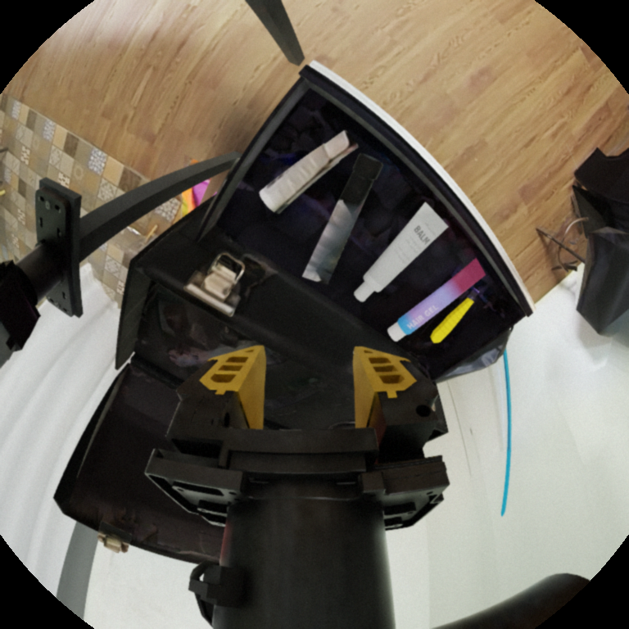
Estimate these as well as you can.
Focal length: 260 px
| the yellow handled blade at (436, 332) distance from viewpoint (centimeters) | 36.7 |
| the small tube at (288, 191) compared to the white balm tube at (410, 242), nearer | small tube |
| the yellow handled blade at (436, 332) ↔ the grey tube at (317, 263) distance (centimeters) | 20.8 |
